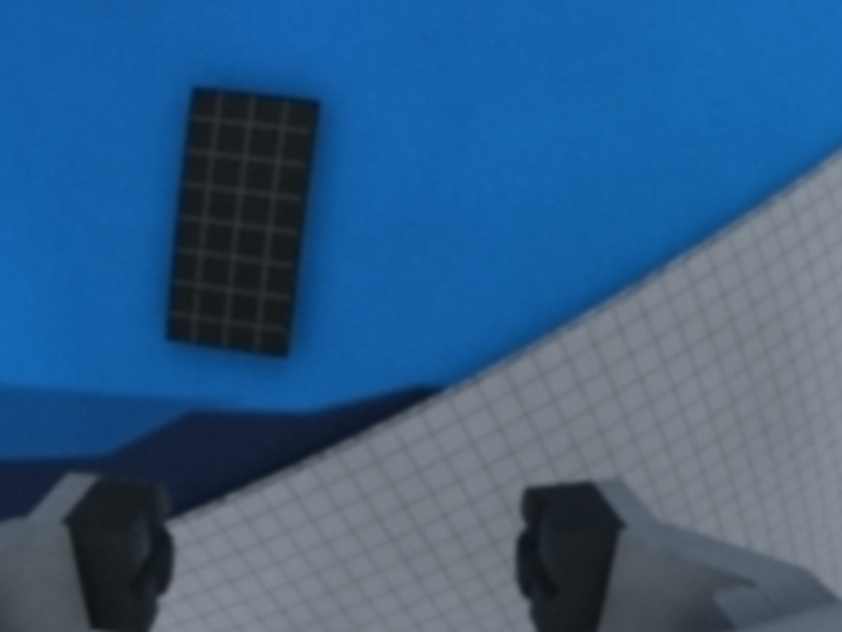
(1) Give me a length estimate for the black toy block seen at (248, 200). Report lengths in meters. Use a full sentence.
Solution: The longest side of the black toy block seen at (248, 200) is approximately 0.062 m.
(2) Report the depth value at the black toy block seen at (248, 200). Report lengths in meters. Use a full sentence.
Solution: The estimated depth of the black toy block seen at (248, 200) from the camera is 0.150 m.
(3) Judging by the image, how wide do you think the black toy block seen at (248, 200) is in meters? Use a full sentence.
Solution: The black toy block seen at (248, 200) measures 0.032 m across.
